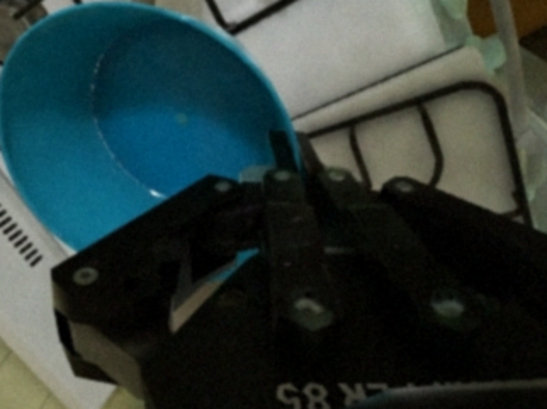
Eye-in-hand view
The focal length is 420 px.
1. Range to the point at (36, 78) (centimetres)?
About 15 cm.
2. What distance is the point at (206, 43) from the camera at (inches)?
Maybe 7 in.
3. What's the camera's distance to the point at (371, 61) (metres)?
Around 0.37 m.
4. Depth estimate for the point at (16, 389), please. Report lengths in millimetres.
Estimated at 524 mm.
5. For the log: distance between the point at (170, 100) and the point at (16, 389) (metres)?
approx 0.53 m
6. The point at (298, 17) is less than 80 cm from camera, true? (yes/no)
Yes.
